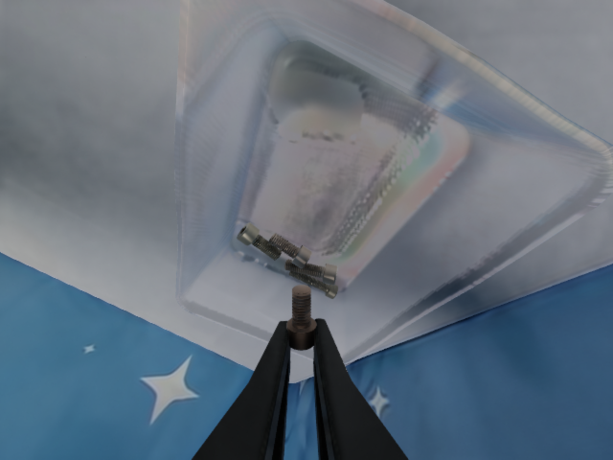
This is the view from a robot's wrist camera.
The actual distance between the surface at (439, 347) and the short bolt @ (301, 259) is close to 13.6 cm.
The distance of the surface at (67, 430) from the surface at (16, 360) is about 8.4 cm.
Relative to the camera, the surface at (465, 296) sits at a depth of 13.8 cm.
The camera is separated from the surface at (489, 447) by 11.4 cm.
